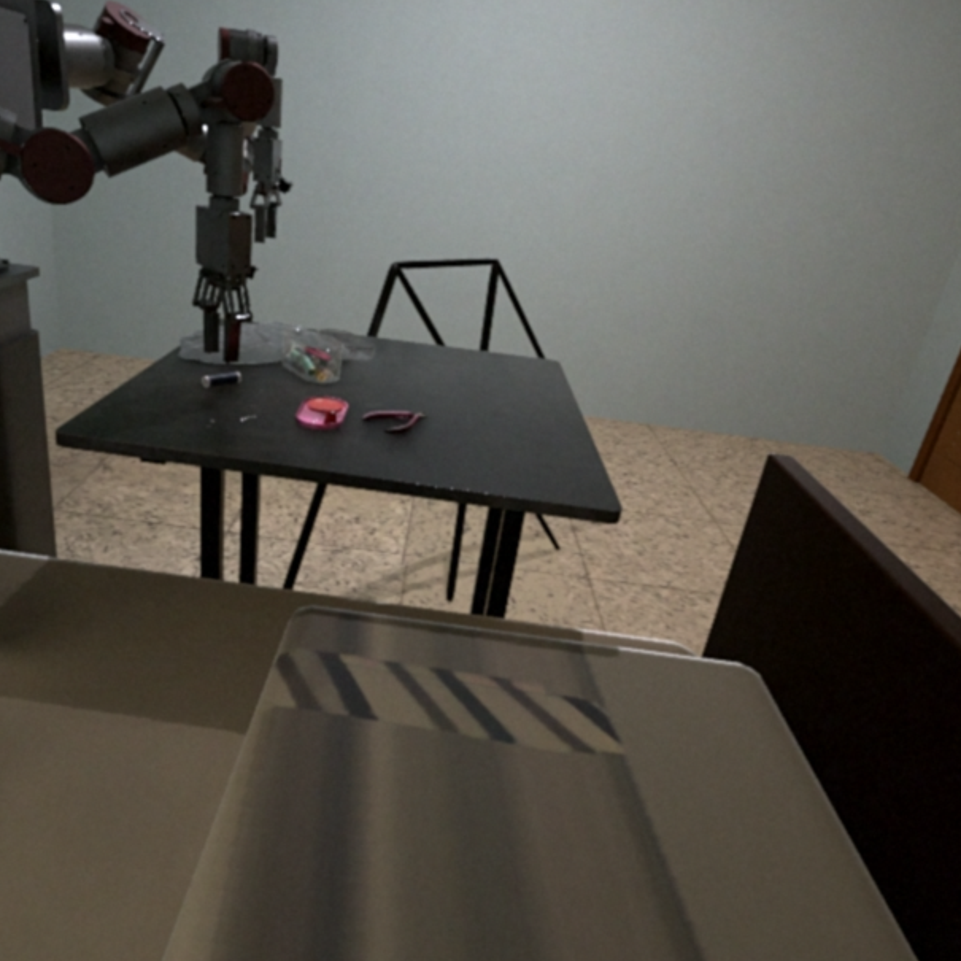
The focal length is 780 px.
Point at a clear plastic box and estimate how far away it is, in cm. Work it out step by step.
Location: (332, 347)
Endpoints: (283, 355), (372, 355)
Size in the image = 372 - 283 = 89 px
Actual size ≈ 15.1 cm
Depth = focal length × actual size / size in the image = 780 × 15.1 / 89 = 132.3 cm
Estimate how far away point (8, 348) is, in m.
1.268
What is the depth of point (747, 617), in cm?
103.4
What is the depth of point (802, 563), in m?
0.906
